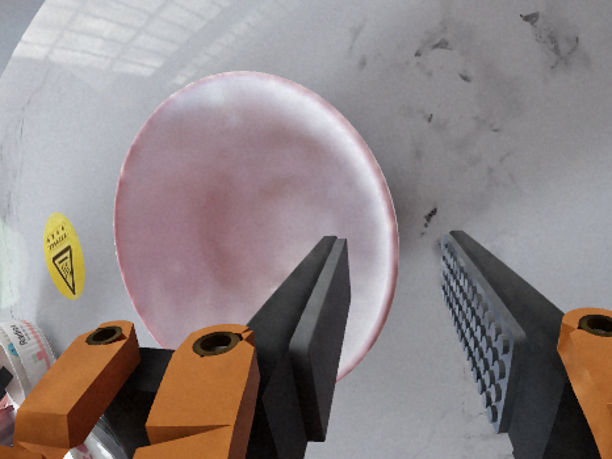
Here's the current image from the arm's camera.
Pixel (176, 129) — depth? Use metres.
roughly 0.176 metres
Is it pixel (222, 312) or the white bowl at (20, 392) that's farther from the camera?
the white bowl at (20, 392)
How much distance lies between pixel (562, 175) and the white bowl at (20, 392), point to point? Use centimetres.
roughly 65.0 centimetres
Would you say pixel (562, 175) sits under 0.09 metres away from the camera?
nope
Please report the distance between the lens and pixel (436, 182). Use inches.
roughly 7.6 inches
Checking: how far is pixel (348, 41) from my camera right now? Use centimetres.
roughly 19.8 centimetres
